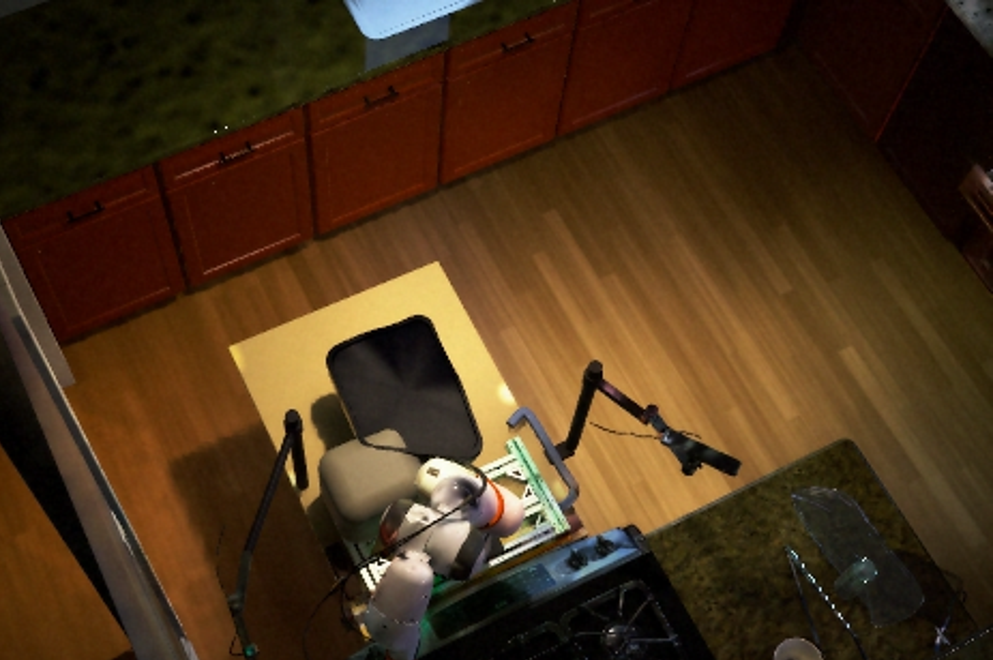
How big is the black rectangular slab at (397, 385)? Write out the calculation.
True size ≈ 34.5 cm
Edge pixels: (374, 330), (428, 456)
Apparent size = √((428 − 374)² + (456 − 330)²) = 137 px
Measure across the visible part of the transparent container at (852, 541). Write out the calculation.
True size ≈ 37.5 cm
Edge pixels: (813, 486), (906, 618)
Apparent size = √((906 − 813)² + (618 − 486)²) = 161 px
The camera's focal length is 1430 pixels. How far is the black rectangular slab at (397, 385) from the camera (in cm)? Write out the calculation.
Distance = focal length × true size ÷ apparent size = 1430 × 34.5 ÷ 137 = 360.1 cm
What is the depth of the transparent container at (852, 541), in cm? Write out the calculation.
Distance = focal length × true size ÷ apparent size = 1430 × 37.5 ÷ 161 = 333.1 cm
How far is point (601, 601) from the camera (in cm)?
331.9
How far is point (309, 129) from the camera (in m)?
4.14
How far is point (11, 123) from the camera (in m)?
3.88
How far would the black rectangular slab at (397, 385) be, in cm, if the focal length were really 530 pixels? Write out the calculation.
Distance = focal length × true size ÷ apparent size = 530 × 34.5 ÷ 137 = 133.5 cm
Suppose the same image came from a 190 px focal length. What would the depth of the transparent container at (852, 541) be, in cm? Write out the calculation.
Distance = focal length × true size ÷ apparent size = 190 × 37.5 ÷ 161 = 44.3 cm
